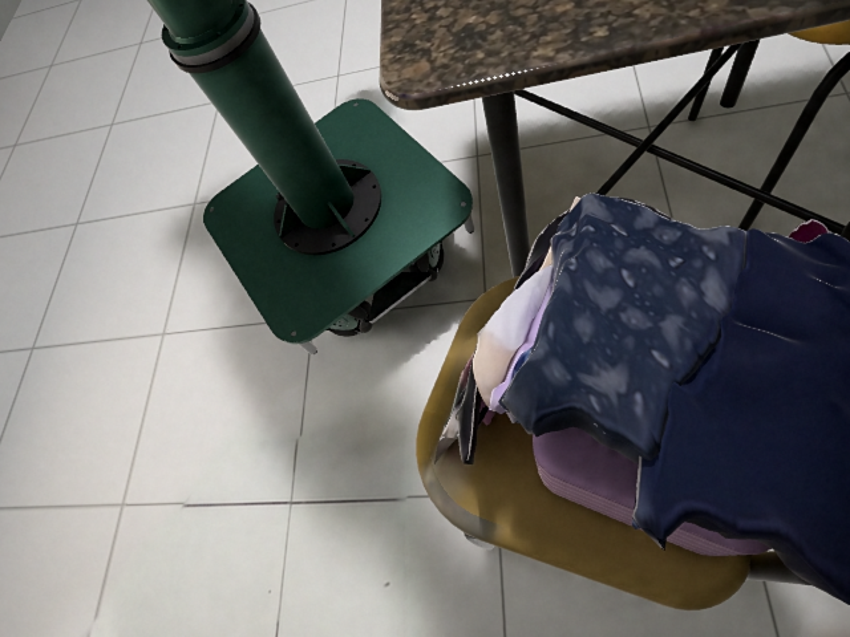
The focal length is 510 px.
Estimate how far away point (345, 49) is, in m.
1.753
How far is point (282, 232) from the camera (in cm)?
110.7
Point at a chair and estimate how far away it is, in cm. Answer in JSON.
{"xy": [770, 179], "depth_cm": 97.8}
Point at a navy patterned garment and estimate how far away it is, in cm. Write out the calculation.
Position in the image: (632, 299)
Edges: (547, 303), (707, 355)
Span in pixels = √((707 − 547)² + (355 − 303)²) = 168 px
Physical span ≈ 11.4 cm
Distance = focal length × physical span / span in pixels = 510 × 11.4 / 168 = 34.6 cm
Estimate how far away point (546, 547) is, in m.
0.528
